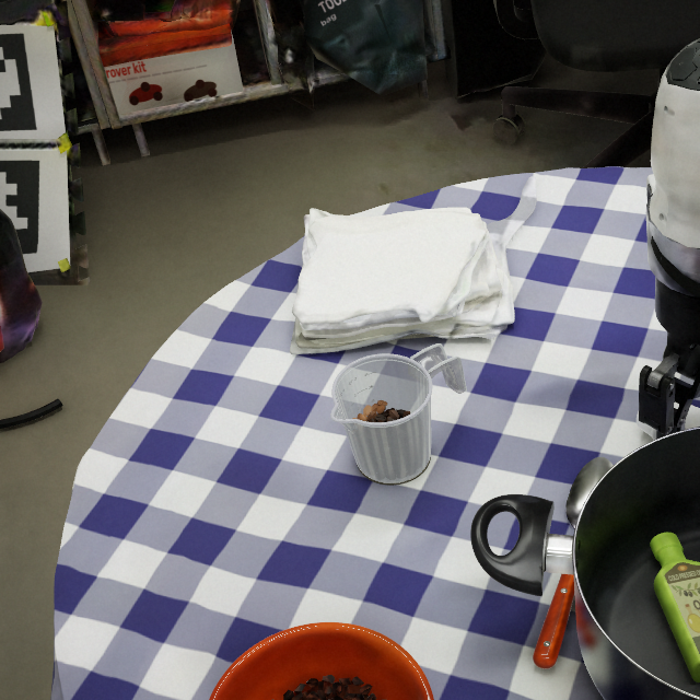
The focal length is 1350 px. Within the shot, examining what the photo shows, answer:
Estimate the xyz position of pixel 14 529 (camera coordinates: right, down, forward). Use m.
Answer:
(-0.534, 0.287, 2.150)

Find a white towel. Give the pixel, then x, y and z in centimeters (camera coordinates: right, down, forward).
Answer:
[368, 291], at (1.7, -5.5, 127.2)

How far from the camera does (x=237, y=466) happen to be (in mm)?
1189

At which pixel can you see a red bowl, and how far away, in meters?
(260, 673), 0.986 meters

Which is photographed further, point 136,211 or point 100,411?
point 136,211

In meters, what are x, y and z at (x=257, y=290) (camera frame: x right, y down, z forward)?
(-0.093, -0.060, 1.359)

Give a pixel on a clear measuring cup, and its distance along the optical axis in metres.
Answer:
[405, 451], 1.116 metres

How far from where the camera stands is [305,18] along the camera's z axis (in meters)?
2.658

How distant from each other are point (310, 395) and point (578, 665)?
14.57 inches

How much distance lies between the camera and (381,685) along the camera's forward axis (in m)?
0.986

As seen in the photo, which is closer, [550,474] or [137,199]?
[550,474]

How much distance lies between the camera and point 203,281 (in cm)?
253.1

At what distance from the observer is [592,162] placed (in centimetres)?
240.0

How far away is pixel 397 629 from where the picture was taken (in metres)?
1.044

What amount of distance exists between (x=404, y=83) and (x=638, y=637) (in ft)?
6.306

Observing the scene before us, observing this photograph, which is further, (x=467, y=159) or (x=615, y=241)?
(x=467, y=159)

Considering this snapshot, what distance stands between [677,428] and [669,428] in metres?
0.030

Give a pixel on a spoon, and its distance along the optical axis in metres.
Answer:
(551, 634), 1.007 metres

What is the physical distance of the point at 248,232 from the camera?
8.597ft

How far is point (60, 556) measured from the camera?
3.735ft

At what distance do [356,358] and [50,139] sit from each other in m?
1.400
